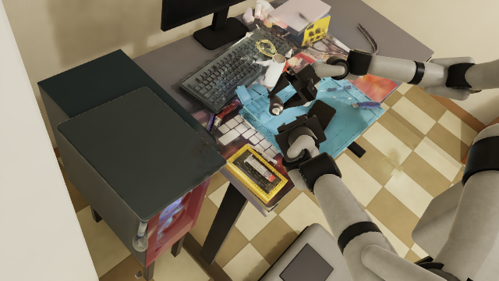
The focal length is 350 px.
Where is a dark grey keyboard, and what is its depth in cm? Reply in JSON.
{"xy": [210, 90], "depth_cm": 104.3}
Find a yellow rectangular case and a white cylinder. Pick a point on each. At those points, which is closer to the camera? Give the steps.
Yellow rectangular case: pixel (241, 171), depth ≈ 90.3 cm
White cylinder: pixel (273, 72), depth ≈ 112.3 cm
Comparison: 90.3 < 112.3
Answer: yellow rectangular case
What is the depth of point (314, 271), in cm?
142.0
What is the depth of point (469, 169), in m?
0.48
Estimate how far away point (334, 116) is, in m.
1.16
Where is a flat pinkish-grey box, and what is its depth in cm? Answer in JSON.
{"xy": [294, 19], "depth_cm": 124.1}
